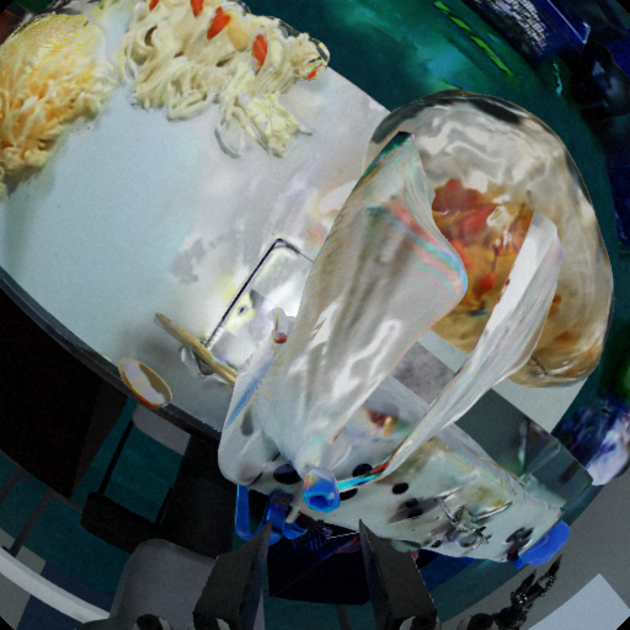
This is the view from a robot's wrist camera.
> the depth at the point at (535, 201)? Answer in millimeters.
203
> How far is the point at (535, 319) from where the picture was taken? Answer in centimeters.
14.9
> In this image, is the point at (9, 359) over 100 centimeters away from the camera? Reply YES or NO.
NO
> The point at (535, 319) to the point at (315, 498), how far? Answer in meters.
0.159
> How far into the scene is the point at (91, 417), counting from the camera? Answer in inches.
22.3
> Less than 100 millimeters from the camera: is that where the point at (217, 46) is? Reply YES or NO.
NO
